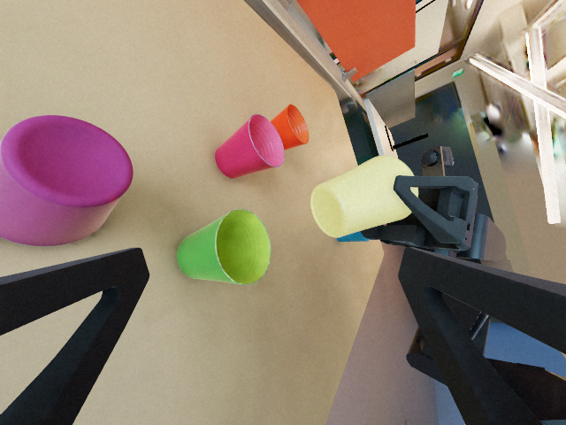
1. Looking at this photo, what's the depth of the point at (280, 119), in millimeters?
380 millimeters
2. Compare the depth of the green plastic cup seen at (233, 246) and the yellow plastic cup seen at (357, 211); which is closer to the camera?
the yellow plastic cup
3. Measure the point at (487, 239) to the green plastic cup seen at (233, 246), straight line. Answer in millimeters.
305 millimeters
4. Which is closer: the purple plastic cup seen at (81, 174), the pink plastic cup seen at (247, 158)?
the purple plastic cup
